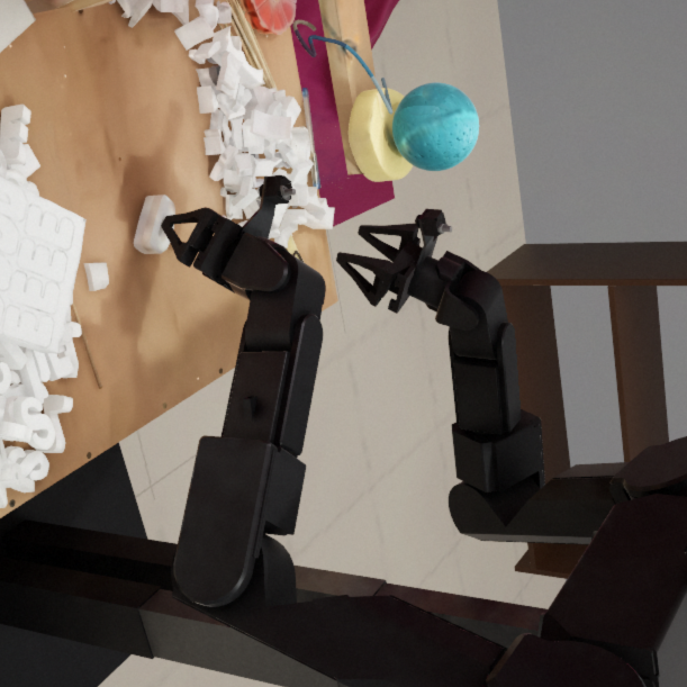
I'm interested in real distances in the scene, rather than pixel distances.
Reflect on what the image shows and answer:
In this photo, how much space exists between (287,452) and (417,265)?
1.285 feet

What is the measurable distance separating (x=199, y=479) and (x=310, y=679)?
1.162 ft

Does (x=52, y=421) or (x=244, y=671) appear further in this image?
(x=244, y=671)

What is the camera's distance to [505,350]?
150.7cm

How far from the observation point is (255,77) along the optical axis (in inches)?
58.95

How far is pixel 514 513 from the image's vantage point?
1582 millimetres

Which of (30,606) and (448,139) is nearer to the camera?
(448,139)

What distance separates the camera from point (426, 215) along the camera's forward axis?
1448mm

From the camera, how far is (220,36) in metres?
1.482

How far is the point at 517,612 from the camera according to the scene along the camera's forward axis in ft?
4.378

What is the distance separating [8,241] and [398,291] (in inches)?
20.73

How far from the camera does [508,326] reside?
1.509 meters

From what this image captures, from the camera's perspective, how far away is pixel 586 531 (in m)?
1.432

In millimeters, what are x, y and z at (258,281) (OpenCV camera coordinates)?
(-91, -66, 1251)

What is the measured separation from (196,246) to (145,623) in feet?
1.697

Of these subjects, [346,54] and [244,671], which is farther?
[244,671]

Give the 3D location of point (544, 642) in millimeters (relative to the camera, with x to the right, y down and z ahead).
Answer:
(179, 267, 1041)

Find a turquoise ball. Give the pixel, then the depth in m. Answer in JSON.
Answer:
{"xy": [448, 132], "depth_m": 1.122}
